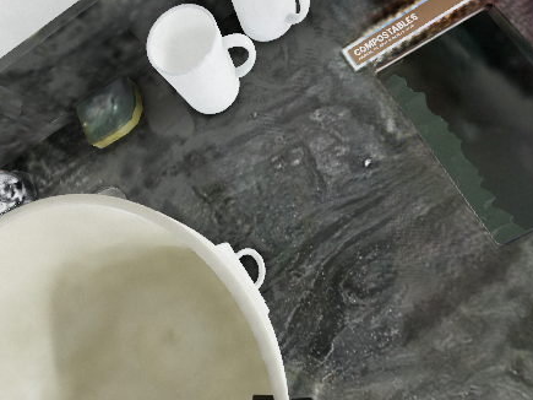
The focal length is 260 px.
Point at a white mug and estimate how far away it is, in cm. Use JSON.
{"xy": [194, 54], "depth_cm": 32.5}
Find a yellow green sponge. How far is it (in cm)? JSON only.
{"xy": [115, 113], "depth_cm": 35.3}
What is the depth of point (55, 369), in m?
0.137
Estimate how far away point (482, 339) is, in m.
0.257
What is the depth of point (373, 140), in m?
0.300
